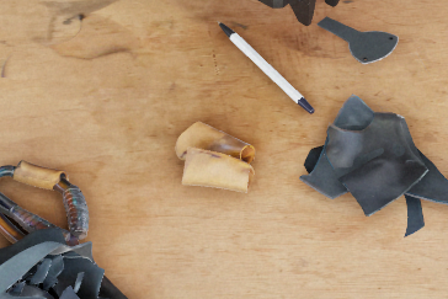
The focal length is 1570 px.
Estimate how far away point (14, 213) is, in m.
1.240
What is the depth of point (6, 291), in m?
1.116
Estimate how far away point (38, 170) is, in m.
1.264
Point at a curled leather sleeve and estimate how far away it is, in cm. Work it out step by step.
Position in the image: (238, 179)
Opposite edges: (184, 165), (253, 176)
Size in pixels = sqrt((253 - 184)**2 + (176 - 165)**2) = 70 px
True size ~ 5.7 cm
Depth = focal length * true size / size in pixels = 1570 * 5.7 / 70 = 127.8 cm
